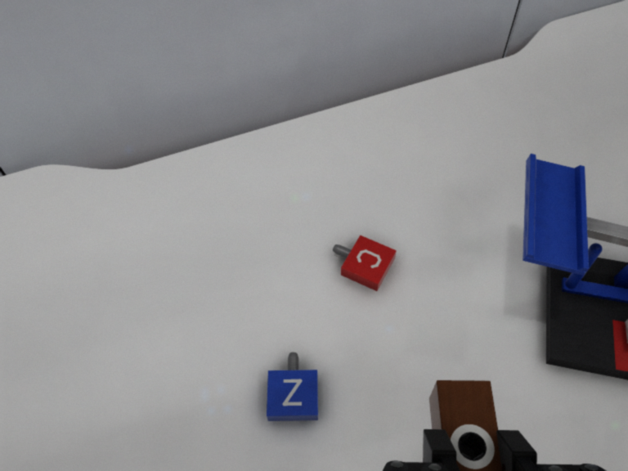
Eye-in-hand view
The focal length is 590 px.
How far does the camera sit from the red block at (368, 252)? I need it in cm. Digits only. 34.8
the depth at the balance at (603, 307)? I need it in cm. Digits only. 32.6
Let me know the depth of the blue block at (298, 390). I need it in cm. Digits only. 30.2
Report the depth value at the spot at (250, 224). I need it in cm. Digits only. 37.2
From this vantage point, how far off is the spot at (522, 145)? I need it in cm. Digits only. 40.6
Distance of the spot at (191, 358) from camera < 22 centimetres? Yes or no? no
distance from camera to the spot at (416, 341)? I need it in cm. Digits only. 32.6
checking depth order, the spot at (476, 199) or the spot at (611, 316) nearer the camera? spot at (611, 316)
